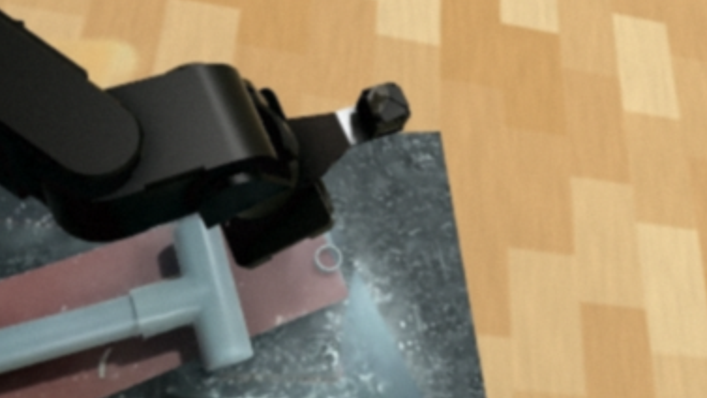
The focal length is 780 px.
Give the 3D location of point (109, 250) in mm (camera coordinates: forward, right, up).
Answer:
(583, -178, -37)

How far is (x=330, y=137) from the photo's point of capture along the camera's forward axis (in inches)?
19.36

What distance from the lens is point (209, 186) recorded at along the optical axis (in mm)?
398

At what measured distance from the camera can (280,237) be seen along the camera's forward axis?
1.599ft

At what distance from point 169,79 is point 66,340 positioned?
22.1 cm

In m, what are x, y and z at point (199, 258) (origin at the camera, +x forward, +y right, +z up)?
(0.559, -0.108, -0.041)

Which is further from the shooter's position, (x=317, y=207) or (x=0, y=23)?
(x=317, y=207)

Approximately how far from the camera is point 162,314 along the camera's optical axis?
544 millimetres

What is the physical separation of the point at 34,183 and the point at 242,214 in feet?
0.390

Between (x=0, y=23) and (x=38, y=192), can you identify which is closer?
(x=0, y=23)

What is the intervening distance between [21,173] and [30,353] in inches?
6.83

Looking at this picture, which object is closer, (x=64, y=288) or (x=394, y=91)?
(x=394, y=91)

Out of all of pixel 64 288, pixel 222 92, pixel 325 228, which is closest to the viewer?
pixel 222 92

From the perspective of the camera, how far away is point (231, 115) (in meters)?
0.399

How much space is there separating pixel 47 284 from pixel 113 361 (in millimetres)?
72

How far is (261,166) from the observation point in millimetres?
410

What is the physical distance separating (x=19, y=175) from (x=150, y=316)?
173 millimetres

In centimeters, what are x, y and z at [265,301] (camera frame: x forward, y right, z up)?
(59.2, -6.6, -7.5)

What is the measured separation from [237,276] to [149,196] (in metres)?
0.220

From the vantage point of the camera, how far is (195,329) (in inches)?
21.77

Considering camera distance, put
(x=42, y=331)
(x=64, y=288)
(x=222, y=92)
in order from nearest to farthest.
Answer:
(x=222, y=92)
(x=42, y=331)
(x=64, y=288)

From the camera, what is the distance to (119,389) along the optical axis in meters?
0.548

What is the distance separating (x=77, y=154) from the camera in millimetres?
361
